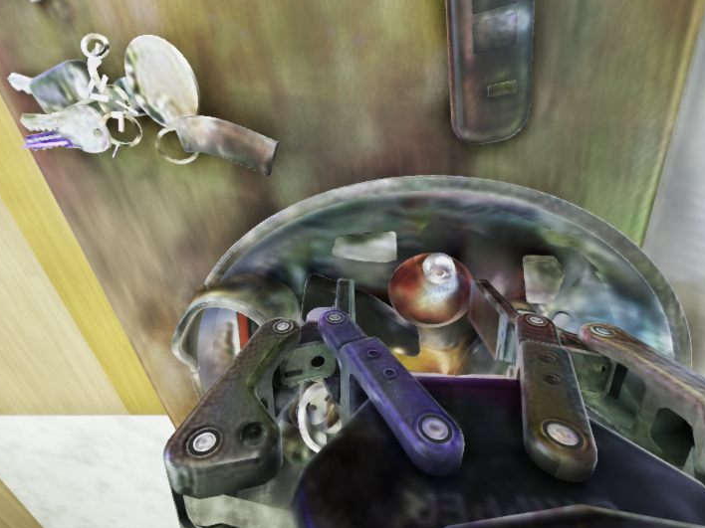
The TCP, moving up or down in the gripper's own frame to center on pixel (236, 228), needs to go 23 millimetres up.
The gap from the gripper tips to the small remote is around 116 millimetres.
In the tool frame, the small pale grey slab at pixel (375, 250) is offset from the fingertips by 16 millimetres left, 16 millimetres up and 24 millimetres forward.
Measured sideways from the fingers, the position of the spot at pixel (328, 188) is 44 millimetres left.
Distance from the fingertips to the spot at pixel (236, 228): 113 millimetres.
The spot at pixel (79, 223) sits 214 millimetres from the gripper's fingertips.
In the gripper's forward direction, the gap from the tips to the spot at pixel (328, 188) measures 37 millimetres.
